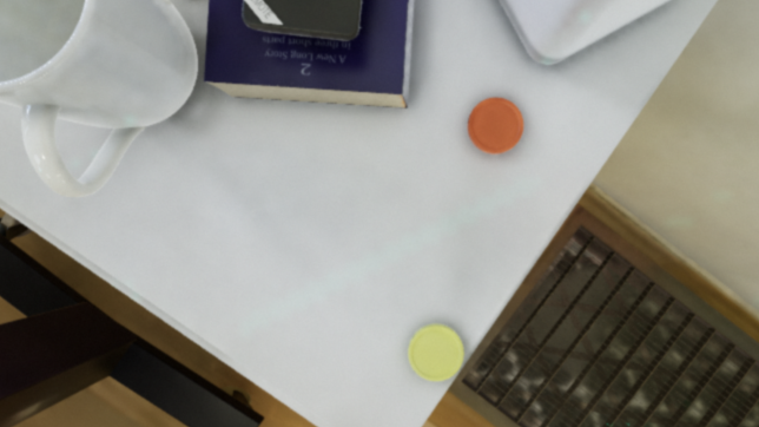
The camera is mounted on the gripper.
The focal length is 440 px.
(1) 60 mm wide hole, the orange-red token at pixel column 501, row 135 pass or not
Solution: yes
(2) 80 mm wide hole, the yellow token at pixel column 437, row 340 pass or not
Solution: yes
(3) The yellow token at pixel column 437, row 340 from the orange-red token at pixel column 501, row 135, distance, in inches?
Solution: 4.9 in or so.
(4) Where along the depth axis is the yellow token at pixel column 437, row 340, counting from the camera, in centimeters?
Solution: Approximately 25.6 cm.
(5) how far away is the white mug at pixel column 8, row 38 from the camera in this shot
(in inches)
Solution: 8.3 in.
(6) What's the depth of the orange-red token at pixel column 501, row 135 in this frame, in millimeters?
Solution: That's 256 mm.
